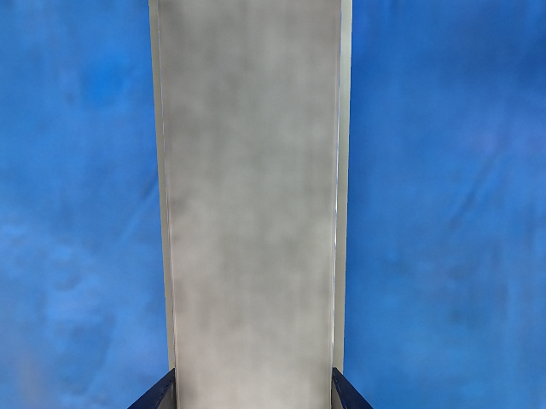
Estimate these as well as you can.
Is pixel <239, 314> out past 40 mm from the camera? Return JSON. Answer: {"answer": true}
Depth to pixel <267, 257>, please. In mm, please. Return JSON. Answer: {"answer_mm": 91}
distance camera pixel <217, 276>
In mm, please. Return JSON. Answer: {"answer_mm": 92}
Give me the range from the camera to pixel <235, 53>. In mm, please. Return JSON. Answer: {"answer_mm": 83}
